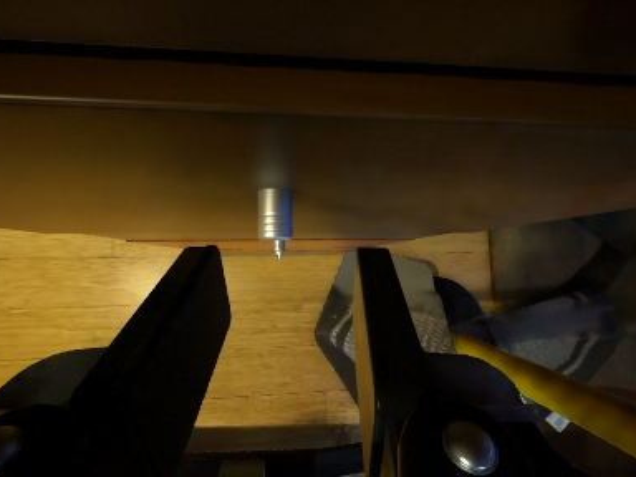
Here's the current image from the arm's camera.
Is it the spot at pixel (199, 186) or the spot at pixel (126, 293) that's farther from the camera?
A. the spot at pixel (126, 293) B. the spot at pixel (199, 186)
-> A.
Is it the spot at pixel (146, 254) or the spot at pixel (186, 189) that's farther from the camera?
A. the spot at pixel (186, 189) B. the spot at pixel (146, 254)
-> B.
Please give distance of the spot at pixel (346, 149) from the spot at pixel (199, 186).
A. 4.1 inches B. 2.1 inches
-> B.
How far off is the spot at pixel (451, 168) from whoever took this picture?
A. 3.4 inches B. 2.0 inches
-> A.
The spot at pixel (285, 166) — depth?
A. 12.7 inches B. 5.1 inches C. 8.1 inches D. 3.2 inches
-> D.
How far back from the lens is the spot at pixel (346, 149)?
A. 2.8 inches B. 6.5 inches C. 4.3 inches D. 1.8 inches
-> A.
